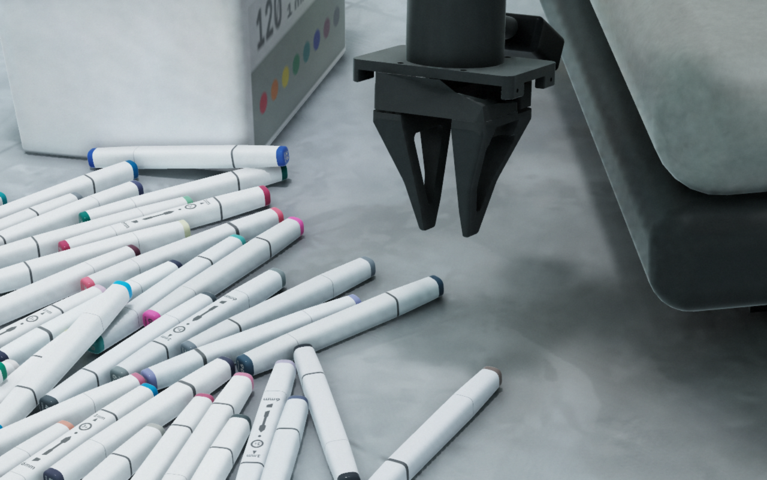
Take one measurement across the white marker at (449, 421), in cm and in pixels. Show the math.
Real span: about 1.7 cm
Edge pixels: (437, 409), (458, 430)
Span in pixels = sqrt((458 - 437)^2 + (430 - 409)^2) = 30 px
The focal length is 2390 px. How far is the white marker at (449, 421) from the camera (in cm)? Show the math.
Depth = focal length * real span / span in pixels = 2390 * 1.7 / 30 = 135.4 cm
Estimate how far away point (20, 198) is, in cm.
168.9
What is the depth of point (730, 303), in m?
1.390
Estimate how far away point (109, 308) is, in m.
1.484
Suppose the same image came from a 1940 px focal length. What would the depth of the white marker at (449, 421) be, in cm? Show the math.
Depth = focal length * real span / span in pixels = 1940 * 1.7 / 30 = 109.9 cm
